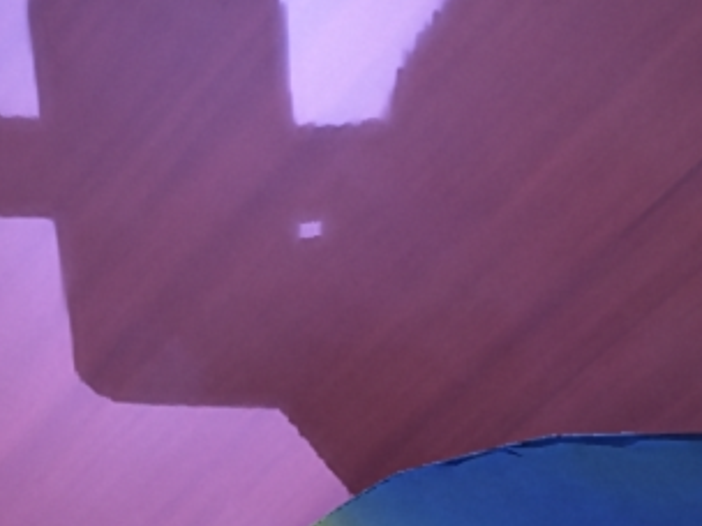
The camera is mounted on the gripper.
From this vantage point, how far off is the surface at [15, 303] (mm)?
Close to 165 mm.
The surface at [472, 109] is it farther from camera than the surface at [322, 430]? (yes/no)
No.
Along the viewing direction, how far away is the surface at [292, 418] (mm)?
Its depth is about 173 mm.
